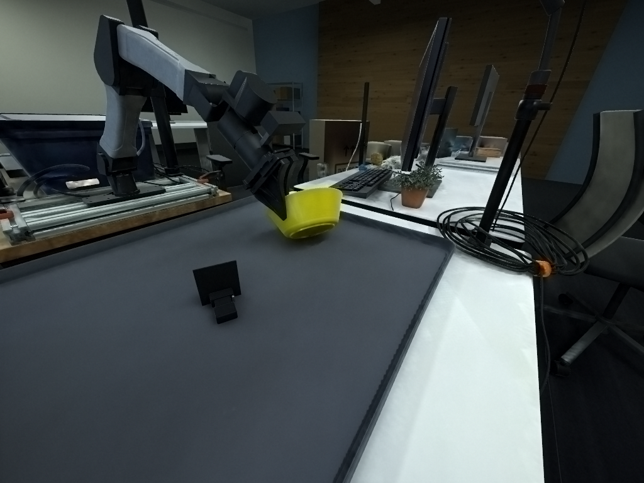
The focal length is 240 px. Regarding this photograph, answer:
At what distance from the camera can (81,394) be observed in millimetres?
256

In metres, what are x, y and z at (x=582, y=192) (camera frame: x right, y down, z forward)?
(1.339, -0.251, 1.234)

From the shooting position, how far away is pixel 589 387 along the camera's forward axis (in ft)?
3.435

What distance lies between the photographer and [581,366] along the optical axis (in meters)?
1.135

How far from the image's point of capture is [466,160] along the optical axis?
171.0 cm

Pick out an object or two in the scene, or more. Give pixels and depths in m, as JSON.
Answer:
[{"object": "potted plant", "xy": [416, 199], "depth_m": 0.757}, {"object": "yellow bowl", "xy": [302, 210], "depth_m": 0.474}, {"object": "coiled black cable", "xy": [544, 266], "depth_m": 0.464}, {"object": "black monitor", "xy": [425, 97], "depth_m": 0.625}, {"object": "black keyboard", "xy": [366, 183], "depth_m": 0.942}]

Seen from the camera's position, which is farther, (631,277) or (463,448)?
(631,277)

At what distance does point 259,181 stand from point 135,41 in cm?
34.6

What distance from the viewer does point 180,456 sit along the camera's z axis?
8.36 inches

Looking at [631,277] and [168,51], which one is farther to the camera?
[631,277]

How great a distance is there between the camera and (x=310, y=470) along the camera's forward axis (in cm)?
20.7

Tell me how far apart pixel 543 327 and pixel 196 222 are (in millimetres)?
771

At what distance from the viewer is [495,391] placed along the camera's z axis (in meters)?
0.275

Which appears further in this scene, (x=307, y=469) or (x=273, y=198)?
(x=273, y=198)

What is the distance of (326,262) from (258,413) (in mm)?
295

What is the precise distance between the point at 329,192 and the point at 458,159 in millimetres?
1653

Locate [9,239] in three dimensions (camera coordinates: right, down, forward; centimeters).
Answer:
(-69.7, -0.4, 53.5)

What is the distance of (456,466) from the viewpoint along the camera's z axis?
21.4cm
